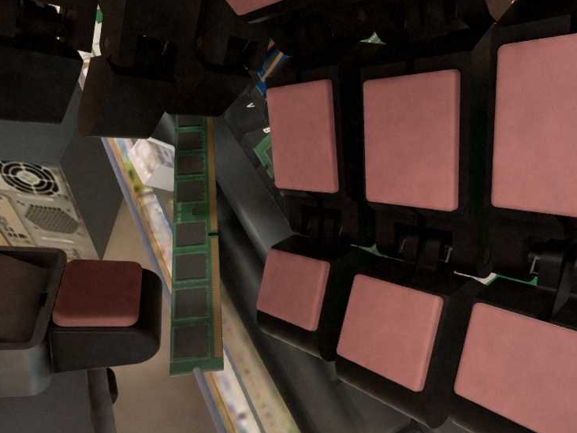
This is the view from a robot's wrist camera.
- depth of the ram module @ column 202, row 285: 170 mm
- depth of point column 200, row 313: 162 mm
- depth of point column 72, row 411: 431 mm
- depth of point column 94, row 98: 166 mm
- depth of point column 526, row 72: 75 mm
